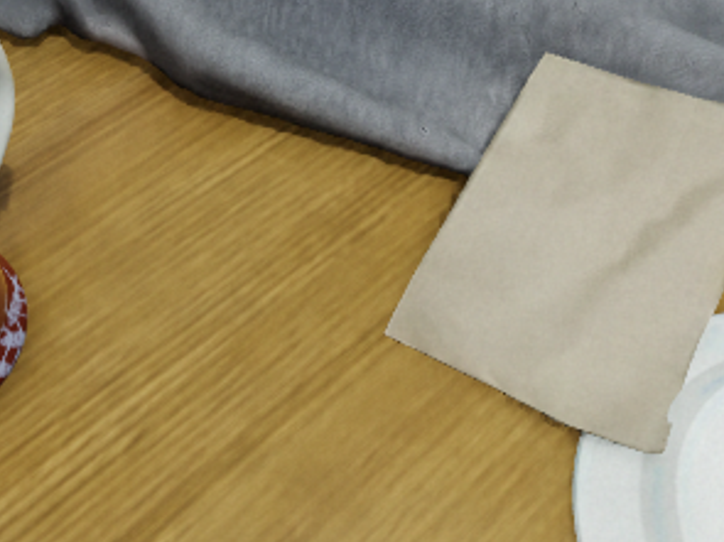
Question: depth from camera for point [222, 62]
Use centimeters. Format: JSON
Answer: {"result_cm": 31.6}

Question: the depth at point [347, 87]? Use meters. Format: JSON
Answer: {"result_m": 0.328}

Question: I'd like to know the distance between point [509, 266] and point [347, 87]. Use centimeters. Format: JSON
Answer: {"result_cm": 10.4}

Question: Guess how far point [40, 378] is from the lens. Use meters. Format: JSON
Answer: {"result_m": 0.246}

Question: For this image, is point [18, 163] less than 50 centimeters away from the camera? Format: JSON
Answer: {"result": true}

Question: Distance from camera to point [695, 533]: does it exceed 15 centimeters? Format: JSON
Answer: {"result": true}

